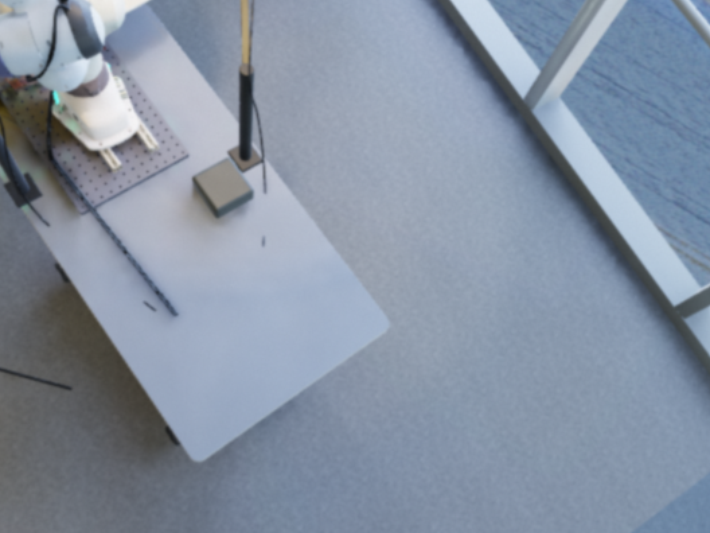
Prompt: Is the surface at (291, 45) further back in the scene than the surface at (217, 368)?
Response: Yes

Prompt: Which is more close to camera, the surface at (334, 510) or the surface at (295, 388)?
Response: surface at (295, 388)

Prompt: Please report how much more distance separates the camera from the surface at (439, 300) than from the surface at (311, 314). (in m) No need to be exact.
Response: 1.0

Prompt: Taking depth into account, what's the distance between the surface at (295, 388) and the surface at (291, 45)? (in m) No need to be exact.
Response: 1.8

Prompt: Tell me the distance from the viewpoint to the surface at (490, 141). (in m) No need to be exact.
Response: 3.2

